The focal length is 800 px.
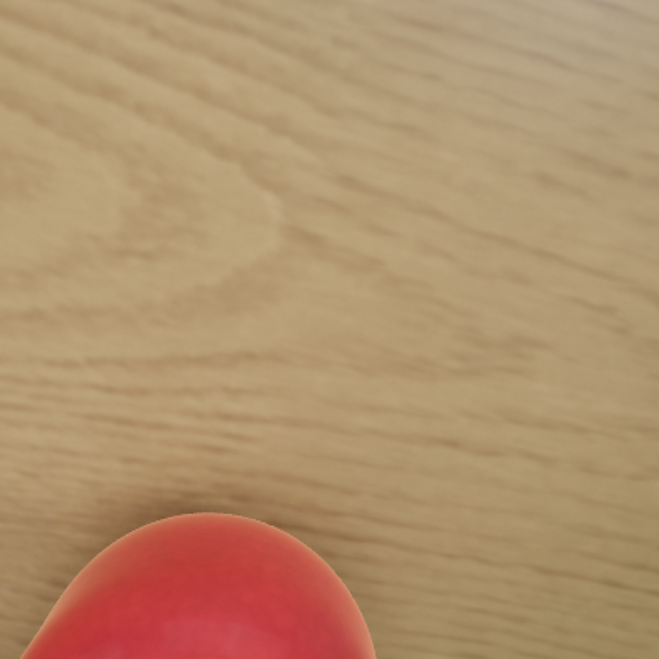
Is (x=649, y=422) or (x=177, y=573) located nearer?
(x=177, y=573)

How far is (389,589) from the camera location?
19.3 cm

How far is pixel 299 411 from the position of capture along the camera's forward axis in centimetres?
18.1

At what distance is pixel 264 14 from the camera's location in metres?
0.163

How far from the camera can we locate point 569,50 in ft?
0.560

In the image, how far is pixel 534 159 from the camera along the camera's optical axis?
17.5 cm

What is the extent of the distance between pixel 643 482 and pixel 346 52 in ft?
0.388

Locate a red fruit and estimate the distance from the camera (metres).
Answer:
(231, 643), 0.122 metres

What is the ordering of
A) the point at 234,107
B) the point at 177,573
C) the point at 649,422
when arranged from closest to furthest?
1. the point at 177,573
2. the point at 234,107
3. the point at 649,422

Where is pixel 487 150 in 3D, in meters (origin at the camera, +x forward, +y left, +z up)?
(0.173, -0.032, 0.037)

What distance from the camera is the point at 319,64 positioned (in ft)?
0.545

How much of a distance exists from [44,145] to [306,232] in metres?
0.057

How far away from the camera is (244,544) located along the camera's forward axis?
0.474 ft

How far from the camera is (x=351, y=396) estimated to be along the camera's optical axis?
181 mm

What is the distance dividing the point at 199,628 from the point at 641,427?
0.382 ft

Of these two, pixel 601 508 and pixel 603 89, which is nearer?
pixel 603 89

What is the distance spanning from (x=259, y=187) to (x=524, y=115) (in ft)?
0.185

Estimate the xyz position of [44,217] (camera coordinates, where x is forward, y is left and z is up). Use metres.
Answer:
(0.166, 0.060, 0.024)
